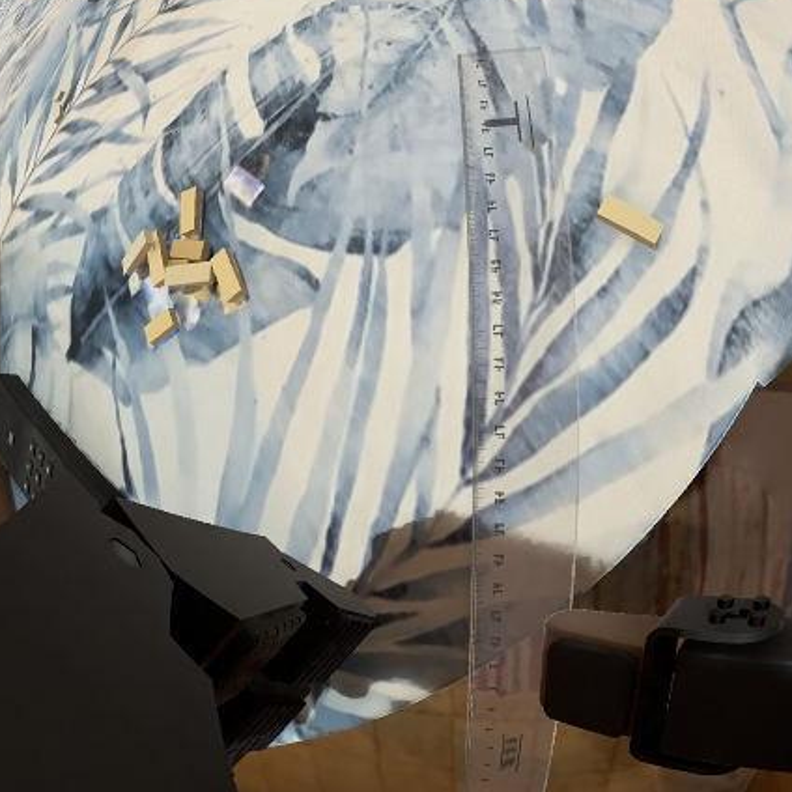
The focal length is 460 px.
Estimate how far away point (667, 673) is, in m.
0.077
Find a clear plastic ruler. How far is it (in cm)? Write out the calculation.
Position in the image: (512, 234)
Opposite edges: (472, 428), (578, 427)
Span in pixels = sqrt((578 - 472)**2 + (428 - 427)**2) = 106 px
True span ~ 2.9 cm
Distance from the camera = focal length * true span / span in pixels = 460 * 2.9 / 106 = 12.6 cm
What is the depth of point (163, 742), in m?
0.016
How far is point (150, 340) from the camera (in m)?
0.155
